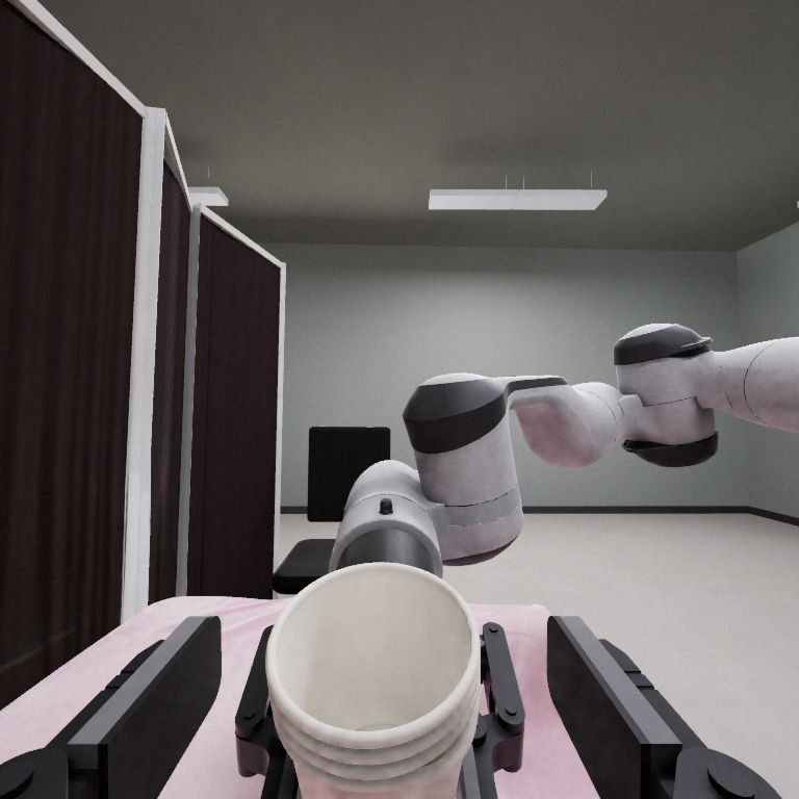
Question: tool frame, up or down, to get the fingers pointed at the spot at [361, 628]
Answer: Down.

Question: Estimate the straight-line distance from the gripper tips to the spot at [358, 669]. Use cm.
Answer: About 8.8 cm.

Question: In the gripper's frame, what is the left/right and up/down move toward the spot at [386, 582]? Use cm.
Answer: Left: 0.2 cm / down: 1.8 cm.

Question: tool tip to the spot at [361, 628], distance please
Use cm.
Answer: About 7.6 cm.

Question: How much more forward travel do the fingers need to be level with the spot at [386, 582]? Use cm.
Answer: About 6.3 cm.

